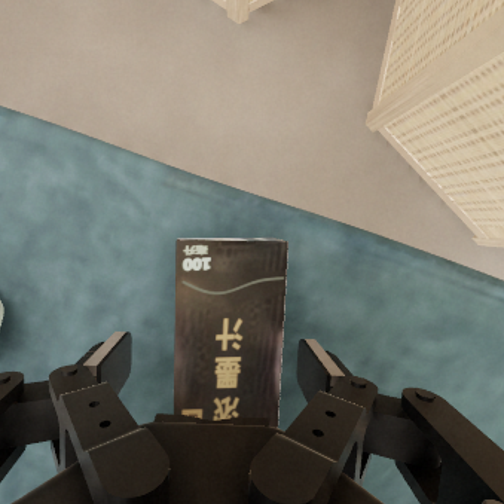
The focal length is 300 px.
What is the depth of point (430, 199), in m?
0.89
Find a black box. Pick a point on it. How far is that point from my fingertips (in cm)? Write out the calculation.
Where the fingertips would meet: pixel (214, 352), depth: about 14.9 cm
Black box: pixel (231, 296), depth: about 12.9 cm
Forward = object depth - fingertip depth = 12.9 - 14.9 = -2.0 cm
Right of the fingertips: about 0.7 cm
Down from the fingertips: about -3.0 cm
Distance = sqrt(forward^2 + right^2 + down^2) = sqrt((-2.0)^2 + 0.7^2 + (-3.0)^2) = 3.7 cm
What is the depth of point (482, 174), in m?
0.68
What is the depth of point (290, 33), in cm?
84.0
